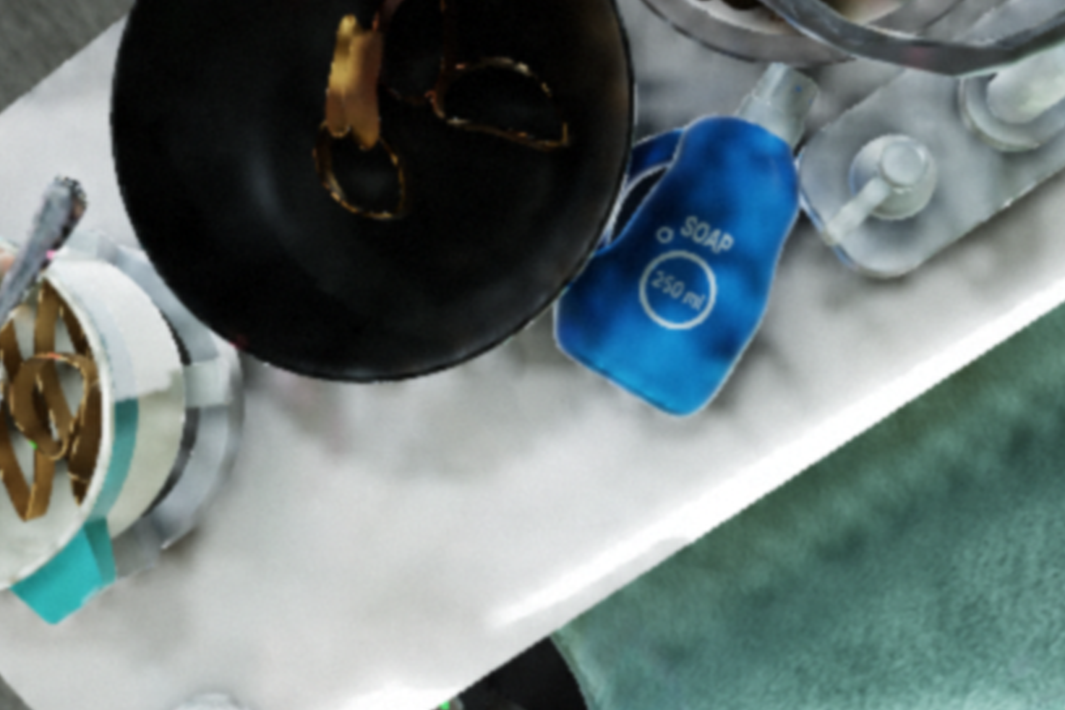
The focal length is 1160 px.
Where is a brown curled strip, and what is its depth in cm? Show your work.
Location: (35, 434)
Edges: (31, 446), (64, 352)
Size in pixels = sqrt((64 - 31)^2 + (446 - 352)^2) = 100 px
Physical size: about 3.7 cm
Depth = focal length * physical size / size in pixels = 1160 * 3.7 / 100 = 42.9 cm
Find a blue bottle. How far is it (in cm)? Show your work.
Location: (693, 225)
Edges: (621, 388), (751, 123)
Size in pixels = sqrt((751 - 621)^2 + (388 - 123)^2) = 295 px
Physical size: about 10.1 cm
Depth = focal length * physical size / size in pixels = 1160 * 10.1 / 295 = 39.7 cm
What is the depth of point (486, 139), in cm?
41.5
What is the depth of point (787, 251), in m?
0.43
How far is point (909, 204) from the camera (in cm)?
38.3
